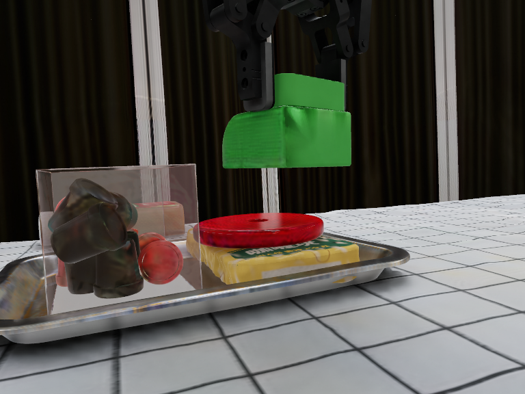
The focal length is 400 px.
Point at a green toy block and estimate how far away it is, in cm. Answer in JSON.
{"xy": [294, 126], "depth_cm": 23.5}
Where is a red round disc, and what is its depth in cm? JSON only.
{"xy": [256, 237], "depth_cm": 25.5}
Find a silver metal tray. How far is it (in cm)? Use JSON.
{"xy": [22, 312], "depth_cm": 22.8}
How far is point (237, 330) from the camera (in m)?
0.193
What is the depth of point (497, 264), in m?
0.287
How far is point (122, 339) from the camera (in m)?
0.189
